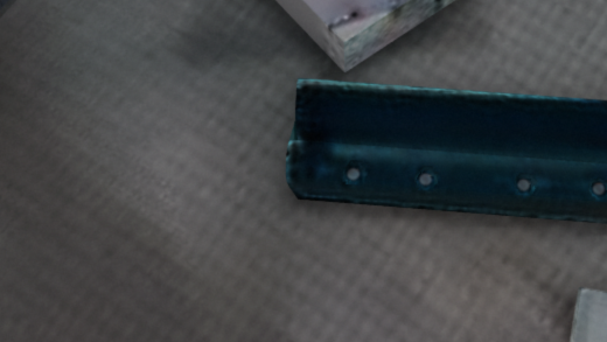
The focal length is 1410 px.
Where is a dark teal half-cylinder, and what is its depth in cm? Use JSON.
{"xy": [534, 147], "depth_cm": 71.7}
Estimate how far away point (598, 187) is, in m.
0.708
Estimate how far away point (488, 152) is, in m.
0.718
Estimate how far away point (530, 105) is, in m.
0.734
